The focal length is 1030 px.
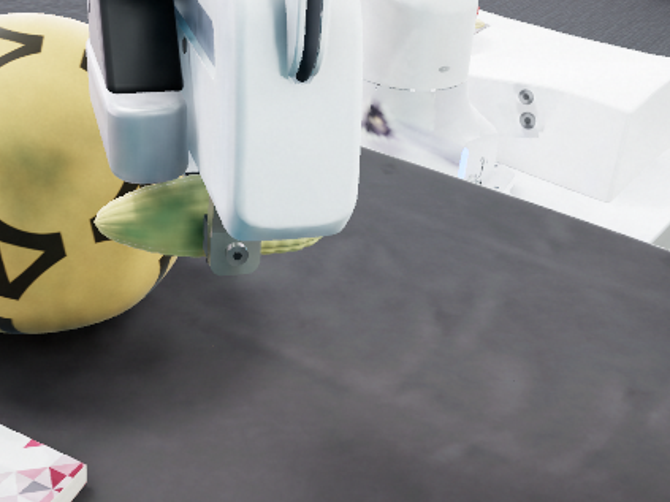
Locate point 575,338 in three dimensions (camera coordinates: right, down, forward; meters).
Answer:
(0.132, 0.048, 0.569)

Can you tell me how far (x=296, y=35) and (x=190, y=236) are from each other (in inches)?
5.21

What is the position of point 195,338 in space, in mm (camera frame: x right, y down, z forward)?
(-73, 45, 539)

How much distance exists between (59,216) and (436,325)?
0.709ft

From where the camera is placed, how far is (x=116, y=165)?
0.32m

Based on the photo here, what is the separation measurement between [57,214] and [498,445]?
8.91 inches

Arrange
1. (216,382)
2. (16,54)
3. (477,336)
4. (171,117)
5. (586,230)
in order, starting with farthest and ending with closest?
1. (586,230)
2. (477,336)
3. (216,382)
4. (16,54)
5. (171,117)

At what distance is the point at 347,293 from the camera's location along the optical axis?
0.59 meters

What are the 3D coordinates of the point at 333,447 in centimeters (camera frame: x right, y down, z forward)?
(-0.1, 8.9, 46.9)

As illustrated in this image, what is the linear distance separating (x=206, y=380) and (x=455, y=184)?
29.9cm

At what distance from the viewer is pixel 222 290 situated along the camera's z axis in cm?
58.3

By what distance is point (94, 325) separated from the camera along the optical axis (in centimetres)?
54.1

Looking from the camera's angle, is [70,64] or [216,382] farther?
[216,382]

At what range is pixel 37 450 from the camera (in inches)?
17.09

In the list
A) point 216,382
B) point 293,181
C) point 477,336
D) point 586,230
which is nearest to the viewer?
point 293,181

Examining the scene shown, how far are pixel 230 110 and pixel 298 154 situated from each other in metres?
0.02

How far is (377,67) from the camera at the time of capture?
0.90 meters

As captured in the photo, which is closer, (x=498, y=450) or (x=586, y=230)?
(x=498, y=450)

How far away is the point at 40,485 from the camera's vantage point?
41.5 centimetres

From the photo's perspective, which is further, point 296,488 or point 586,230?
point 586,230

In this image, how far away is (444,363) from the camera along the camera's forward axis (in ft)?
1.76

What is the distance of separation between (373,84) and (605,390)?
453 millimetres

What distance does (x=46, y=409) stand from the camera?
18.76 inches
